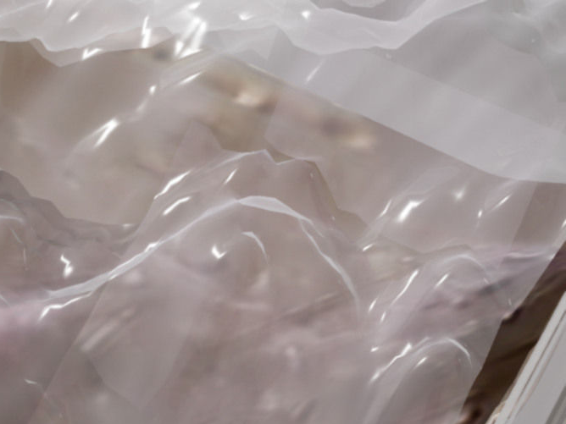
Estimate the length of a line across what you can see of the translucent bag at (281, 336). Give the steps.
Physical span ≈ 7.0 cm
Edges: (120, 259), (391, 388)
Span in pixels = √((391 - 120)² + (388 - 259)²) = 300 px
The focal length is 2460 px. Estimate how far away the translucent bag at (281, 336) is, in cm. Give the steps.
Depth = focal length × physical span / span in pixels = 2460 × 7.0 / 300 = 57.4 cm
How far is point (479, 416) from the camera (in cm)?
59.6
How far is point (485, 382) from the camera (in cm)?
60.2
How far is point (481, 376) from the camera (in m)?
0.604
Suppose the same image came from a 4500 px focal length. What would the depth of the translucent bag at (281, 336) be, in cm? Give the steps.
Depth = focal length × physical span / span in pixels = 4500 × 7.0 / 300 = 105.0 cm
